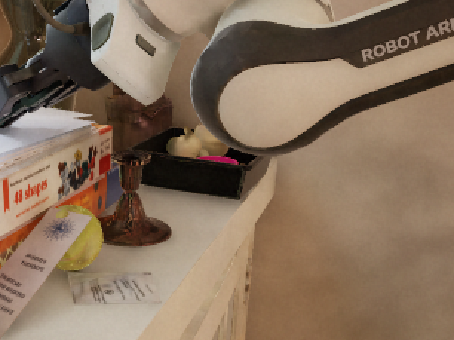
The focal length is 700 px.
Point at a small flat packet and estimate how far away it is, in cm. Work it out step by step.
Pixel: (126, 293)
Endpoints: (71, 288), (156, 288)
Size in pixels = 156 − 71 = 85 px
True size ≈ 7.8 cm
Distance = focal length × true size ÷ size in pixels = 700 × 7.8 ÷ 85 = 64.2 cm
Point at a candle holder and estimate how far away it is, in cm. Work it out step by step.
Pixel: (143, 227)
Endpoints: (120, 150), (139, 246)
Size in pixels = √((139 − 120)² + (246 − 150)²) = 98 px
True size ≈ 10.9 cm
Distance = focal length × true size ÷ size in pixels = 700 × 10.9 ÷ 98 = 77.9 cm
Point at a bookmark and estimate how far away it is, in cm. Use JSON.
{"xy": [55, 241], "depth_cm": 62.5}
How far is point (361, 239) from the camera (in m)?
1.13
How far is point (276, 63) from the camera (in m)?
0.46
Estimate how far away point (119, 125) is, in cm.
109.6
